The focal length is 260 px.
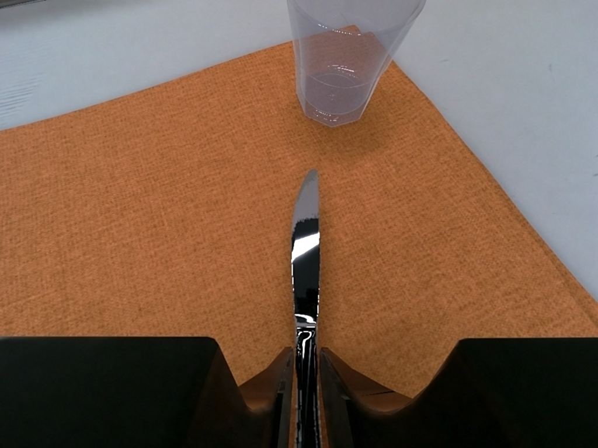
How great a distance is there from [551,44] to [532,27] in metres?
0.031

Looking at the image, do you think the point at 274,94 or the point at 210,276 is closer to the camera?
the point at 210,276

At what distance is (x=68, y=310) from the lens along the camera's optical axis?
17.0 centimetres

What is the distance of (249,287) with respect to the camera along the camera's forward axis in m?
0.179

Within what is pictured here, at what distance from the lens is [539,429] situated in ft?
0.052

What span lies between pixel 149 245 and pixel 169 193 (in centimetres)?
4.3

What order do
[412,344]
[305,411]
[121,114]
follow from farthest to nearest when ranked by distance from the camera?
[121,114]
[412,344]
[305,411]

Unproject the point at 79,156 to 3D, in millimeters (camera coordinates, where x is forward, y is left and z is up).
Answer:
(211, 182, 56)

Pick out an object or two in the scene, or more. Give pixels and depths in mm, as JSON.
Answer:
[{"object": "silver table knife", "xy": [308, 318], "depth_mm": 129}]

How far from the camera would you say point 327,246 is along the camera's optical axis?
190 mm

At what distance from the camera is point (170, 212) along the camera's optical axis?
0.645 ft

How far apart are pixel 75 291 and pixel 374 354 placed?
0.205 meters

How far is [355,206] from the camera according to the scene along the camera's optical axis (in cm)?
20.2

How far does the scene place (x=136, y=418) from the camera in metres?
0.016

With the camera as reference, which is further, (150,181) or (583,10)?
(583,10)

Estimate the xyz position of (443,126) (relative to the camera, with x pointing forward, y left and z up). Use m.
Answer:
(0.213, -0.121, 0.081)

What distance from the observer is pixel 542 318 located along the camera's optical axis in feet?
0.526

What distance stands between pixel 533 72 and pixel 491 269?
0.239 metres
